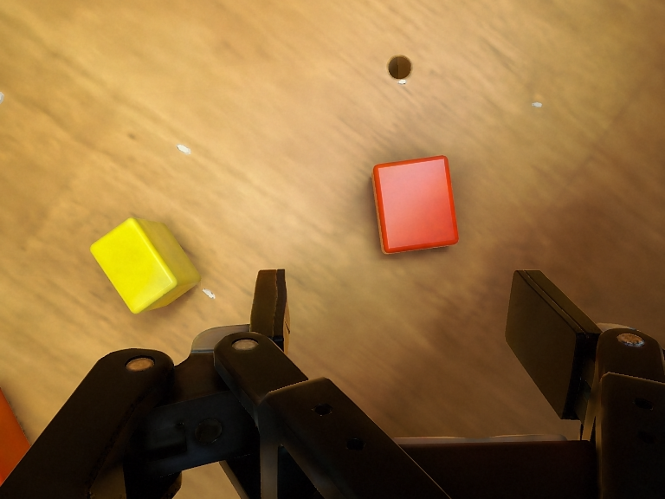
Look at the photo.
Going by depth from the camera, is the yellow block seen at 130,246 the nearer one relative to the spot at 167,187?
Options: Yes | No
Yes
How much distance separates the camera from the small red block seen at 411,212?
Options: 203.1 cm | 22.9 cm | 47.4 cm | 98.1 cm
22.9 cm
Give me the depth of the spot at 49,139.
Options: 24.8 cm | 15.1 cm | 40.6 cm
24.8 cm
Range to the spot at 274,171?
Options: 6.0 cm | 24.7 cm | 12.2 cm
24.7 cm
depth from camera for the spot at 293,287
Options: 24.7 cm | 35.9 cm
24.7 cm
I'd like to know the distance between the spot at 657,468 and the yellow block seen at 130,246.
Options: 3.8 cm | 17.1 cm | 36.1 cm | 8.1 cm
17.1 cm
